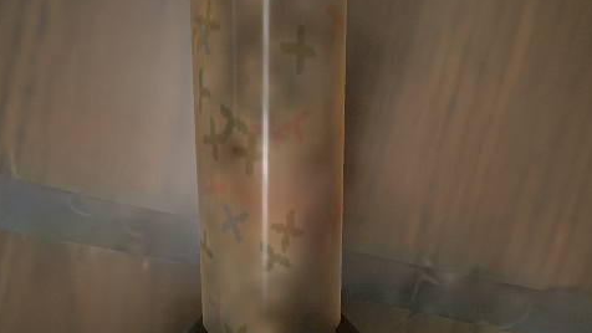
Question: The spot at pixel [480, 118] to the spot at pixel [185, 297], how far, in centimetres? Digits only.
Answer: 10.2

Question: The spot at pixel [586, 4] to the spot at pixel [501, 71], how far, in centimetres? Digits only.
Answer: 2.9

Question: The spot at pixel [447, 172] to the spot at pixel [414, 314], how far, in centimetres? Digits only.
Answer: 4.6

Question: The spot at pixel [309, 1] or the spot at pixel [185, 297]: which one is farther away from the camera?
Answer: spot at pixel [185, 297]

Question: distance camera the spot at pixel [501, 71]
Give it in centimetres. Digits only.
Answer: 12.5

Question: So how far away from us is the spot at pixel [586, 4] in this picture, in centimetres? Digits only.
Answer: 12.3

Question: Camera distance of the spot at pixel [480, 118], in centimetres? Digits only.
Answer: 12.7

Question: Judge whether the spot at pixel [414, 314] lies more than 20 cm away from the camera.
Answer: No.

